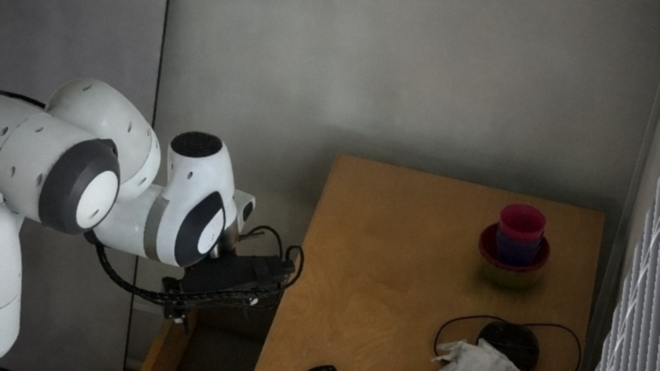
### In the actual world, point <300, 195> is how far from the blue cup located at <520, 246>? Give it in m. Reply in plain English.
Around 0.60 metres, point to point.

### In the actual world, point <227, 11> is how far from point <569, 263>? Give it in m. Reply in plain English.
Around 0.75 metres, point to point.

### In the actual world, point <138, 278> is how far from point <349, 348>? Give it in m. Reply in plain English.
Around 0.93 metres, point to point.

### In the actual world, point <595, 331> is how far from point <534, 10>? Give it in m. Reply in plain English.
Around 0.71 metres, point to point.

### Depth of point <227, 11> from the viewer? Give it in m. Reply in plain English.
2.94 metres.

